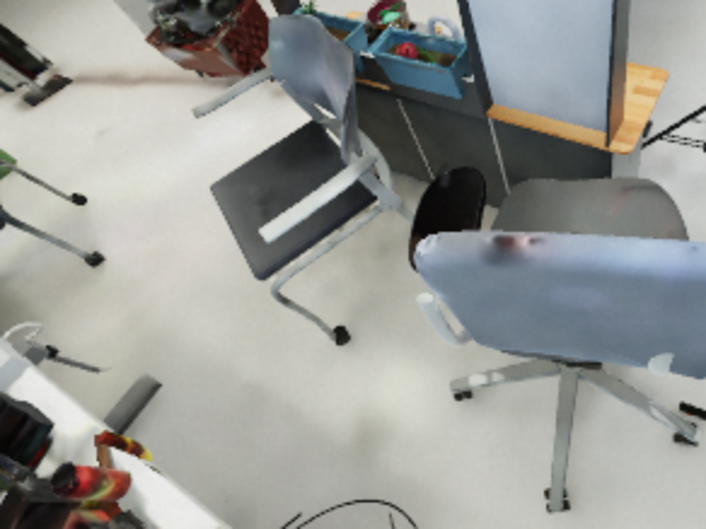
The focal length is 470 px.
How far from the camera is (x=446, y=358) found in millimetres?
1502

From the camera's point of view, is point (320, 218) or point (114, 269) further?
point (114, 269)

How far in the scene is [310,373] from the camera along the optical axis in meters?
1.69

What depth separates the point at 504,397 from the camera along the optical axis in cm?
136.8

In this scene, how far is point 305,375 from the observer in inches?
66.77

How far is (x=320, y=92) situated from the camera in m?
1.42

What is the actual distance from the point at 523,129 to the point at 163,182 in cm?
189.4

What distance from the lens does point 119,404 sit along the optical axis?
6.277ft

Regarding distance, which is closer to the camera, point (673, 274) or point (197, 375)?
point (673, 274)

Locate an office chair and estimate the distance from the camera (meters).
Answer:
(605,291), 0.457 meters

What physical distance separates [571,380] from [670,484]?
0.35m

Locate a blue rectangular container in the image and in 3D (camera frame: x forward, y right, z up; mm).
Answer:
[458, 64], at (1058, 253, 483)

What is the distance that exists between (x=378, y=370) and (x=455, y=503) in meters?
0.45

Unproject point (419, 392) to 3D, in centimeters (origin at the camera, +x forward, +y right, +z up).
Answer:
(149.3, 22.4, -38.7)

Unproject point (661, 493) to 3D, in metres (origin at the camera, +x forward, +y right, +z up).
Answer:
(1.087, 0.773, -0.582)

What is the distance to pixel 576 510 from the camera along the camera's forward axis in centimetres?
116.5

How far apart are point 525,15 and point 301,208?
0.65 metres

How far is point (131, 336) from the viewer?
2.10 meters

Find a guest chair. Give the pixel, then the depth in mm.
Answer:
(284,182), 1514 mm

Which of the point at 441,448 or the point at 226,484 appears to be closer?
the point at 441,448
